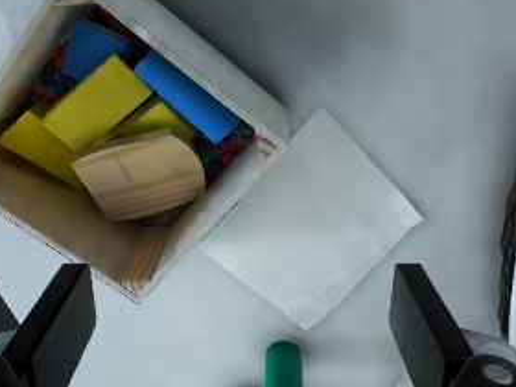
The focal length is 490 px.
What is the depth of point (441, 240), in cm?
32.7
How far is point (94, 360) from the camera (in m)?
0.39
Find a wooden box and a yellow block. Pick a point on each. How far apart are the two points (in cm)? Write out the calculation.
Wooden box: at (131, 247), depth ~ 30.9 cm
Yellow block: at (85, 118), depth ~ 27.4 cm
Gap in the image plane ~ 8.1 cm
Depth gap = 30.9 - 27.4 = 3.5 cm
Distance = sqrt(gap in the image plane**2 + depth gap**2) = sqrt(8.1**2 + 3.5**2) = 8.8 cm
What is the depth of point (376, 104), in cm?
29.4
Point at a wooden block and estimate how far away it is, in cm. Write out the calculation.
Position in the image: (135, 166)
Opposite edges: (88, 189), (200, 157)
Size in pixels = sqrt((200 - 88)**2 + (189 - 157)**2) = 116 px
True size ~ 7.0 cm
Distance = focal length * true size / size in pixels = 490 * 7.0 / 116 = 29.6 cm
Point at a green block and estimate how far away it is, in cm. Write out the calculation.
Position in the image: (277, 386)
Opposite edges: (263, 378), (303, 377)
Size in pixels = sqrt((303 - 263)**2 + (378 - 377)**2) = 40 px
True size ~ 2.8 cm
Distance = focal length * true size / size in pixels = 490 * 2.8 / 40 = 34.3 cm
